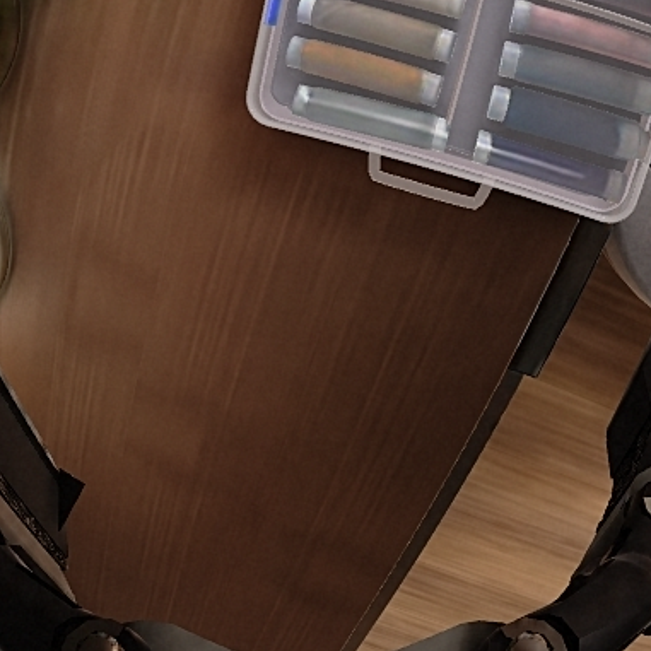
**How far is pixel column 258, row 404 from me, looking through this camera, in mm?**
Roughly 360 millimetres from the viewpoint.

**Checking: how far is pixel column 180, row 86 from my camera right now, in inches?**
Somewhere near 11.7 inches.

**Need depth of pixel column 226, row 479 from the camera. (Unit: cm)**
Somewhere near 38.8 centimetres.

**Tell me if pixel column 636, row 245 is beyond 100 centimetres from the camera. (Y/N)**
N.

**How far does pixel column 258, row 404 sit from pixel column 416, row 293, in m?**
Estimated: 0.111 metres.

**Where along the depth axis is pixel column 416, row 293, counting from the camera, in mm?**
It's about 314 millimetres away.

